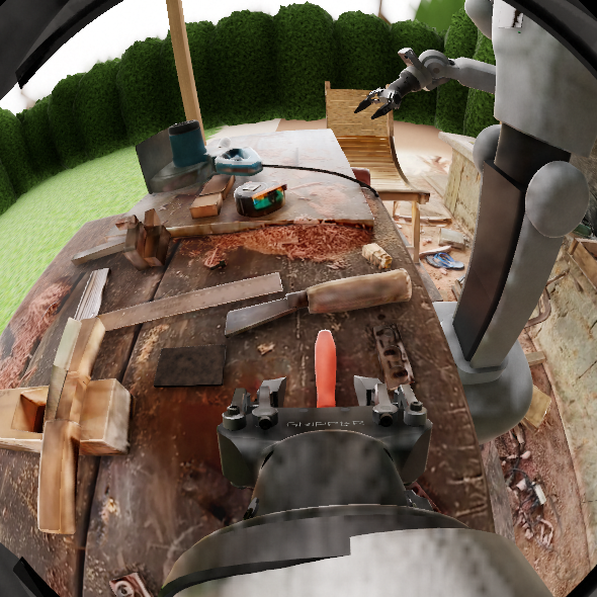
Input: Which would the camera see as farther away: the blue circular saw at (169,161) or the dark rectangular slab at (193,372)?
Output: blue circular saw
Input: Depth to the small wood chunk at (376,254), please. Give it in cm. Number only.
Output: 39.9
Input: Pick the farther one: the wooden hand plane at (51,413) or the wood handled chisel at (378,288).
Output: wood handled chisel
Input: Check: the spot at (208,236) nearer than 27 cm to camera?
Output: no
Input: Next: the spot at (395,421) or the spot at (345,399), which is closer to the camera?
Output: spot at (395,421)
